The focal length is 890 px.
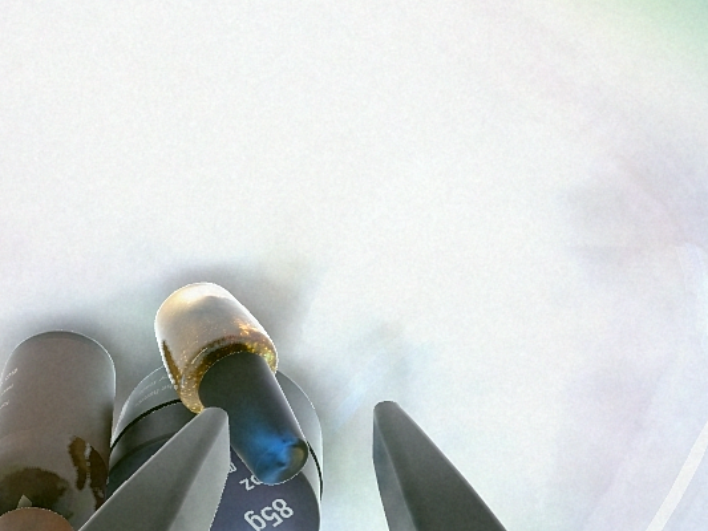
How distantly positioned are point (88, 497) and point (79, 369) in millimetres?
50

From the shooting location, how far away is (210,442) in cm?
17.6

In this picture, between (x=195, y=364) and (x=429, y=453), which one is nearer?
(x=429, y=453)

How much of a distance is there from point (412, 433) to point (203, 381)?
0.324 ft

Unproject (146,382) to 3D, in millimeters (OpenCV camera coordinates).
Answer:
(-71, 40, 304)

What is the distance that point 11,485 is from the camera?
23.7 cm

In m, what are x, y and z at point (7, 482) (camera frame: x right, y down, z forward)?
(-0.093, 0.058, 0.238)

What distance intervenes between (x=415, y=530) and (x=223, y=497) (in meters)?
0.142

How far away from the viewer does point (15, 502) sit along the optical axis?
23.6 centimetres

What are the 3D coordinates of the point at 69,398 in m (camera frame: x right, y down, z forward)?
(-0.086, 0.040, 0.268)

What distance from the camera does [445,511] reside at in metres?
0.149

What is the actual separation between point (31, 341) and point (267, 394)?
95 millimetres

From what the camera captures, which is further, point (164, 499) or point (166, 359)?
point (166, 359)

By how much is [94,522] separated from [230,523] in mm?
142

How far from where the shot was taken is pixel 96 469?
25.3 cm

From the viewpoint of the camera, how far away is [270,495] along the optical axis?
10.97 inches

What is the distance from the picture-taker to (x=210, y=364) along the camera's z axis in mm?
259

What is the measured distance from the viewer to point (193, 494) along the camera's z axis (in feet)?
0.532

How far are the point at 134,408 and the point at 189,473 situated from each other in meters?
0.138

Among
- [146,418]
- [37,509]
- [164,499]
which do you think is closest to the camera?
[164,499]

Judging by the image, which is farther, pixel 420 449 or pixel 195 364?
pixel 195 364

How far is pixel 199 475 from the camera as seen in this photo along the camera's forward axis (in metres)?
0.167

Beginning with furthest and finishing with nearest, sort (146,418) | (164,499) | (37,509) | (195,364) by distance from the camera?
(146,418)
(195,364)
(37,509)
(164,499)
